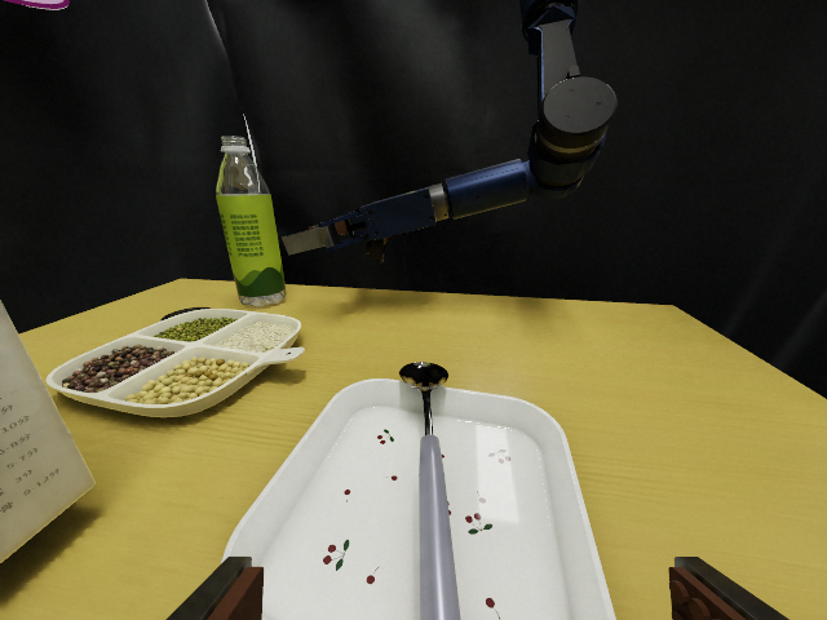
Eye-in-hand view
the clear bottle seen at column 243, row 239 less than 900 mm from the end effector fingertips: Yep
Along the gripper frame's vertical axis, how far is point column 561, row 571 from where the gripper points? 49 mm down
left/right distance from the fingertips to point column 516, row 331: 111 mm to the right
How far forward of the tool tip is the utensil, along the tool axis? Around 47 mm
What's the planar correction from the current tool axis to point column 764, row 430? 239 mm to the right and 11 mm down
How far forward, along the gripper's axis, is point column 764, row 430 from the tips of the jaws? Around 157 mm
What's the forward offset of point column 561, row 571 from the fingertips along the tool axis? Around 75 mm
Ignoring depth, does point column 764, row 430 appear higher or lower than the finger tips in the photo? Higher
